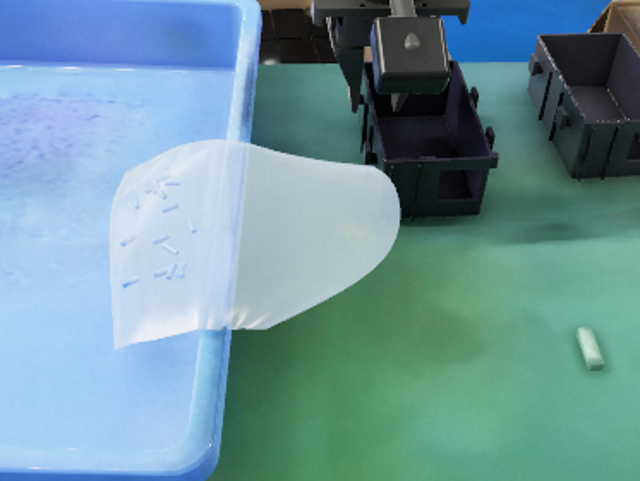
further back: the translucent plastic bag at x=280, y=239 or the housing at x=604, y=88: The housing
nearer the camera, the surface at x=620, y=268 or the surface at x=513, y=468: The surface at x=513, y=468
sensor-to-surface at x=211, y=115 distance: 72 cm
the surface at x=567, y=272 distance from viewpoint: 62 cm
